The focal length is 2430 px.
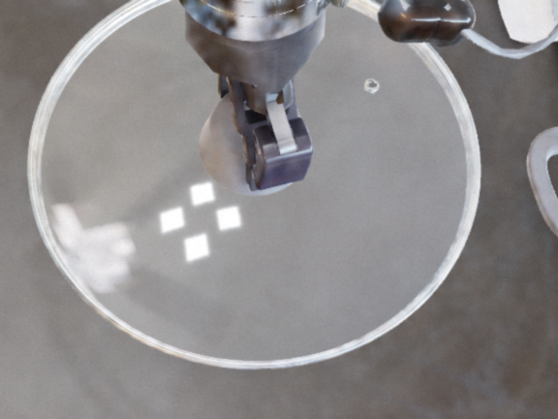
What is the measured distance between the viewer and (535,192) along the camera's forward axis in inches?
56.76

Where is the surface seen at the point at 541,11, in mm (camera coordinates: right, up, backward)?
(172, 130, -1593)

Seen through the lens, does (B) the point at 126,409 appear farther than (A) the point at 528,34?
No

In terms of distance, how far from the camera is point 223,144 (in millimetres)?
1391

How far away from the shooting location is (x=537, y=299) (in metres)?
1.499

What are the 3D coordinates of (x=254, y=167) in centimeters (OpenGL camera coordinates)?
(-1.4, 2.3, -133.6)

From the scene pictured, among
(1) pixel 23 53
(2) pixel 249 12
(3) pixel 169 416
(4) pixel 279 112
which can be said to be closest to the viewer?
(2) pixel 249 12

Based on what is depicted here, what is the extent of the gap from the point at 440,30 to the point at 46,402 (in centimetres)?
37.3

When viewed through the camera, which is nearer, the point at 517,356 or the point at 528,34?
the point at 517,356

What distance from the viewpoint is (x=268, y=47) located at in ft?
4.115

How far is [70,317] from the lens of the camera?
1.487 meters

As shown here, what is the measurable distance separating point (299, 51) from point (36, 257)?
12.01 inches

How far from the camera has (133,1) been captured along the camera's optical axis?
4.875 feet

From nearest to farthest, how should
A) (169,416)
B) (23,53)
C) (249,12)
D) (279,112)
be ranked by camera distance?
(249,12)
(279,112)
(169,416)
(23,53)

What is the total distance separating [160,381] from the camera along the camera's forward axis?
4.817 ft

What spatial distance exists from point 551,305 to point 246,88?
28.8 centimetres

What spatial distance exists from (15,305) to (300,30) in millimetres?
330

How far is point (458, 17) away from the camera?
1.243m

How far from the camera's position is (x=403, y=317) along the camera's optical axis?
4.568 feet

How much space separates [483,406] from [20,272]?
0.973ft

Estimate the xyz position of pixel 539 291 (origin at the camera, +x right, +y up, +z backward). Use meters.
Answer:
(0.161, -0.051, -1.501)

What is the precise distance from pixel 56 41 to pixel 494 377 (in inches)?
14.30
